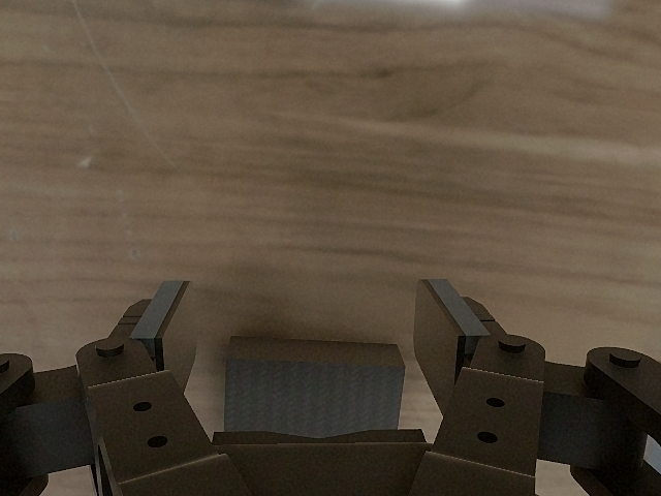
The photo places pixel (x=281, y=278) at a depth of 234 mm.
The estimated depth of pixel (x=507, y=93) from the camera is 220 mm.
The distance between the lens and pixel (x=426, y=475) is 66 mm.
Measured point to point, pixel (x=507, y=93) and pixel (x=362, y=78) are 53 mm apart.
Straight-line distance, pixel (x=535, y=283) to pixel (x=281, y=278): 100 mm.
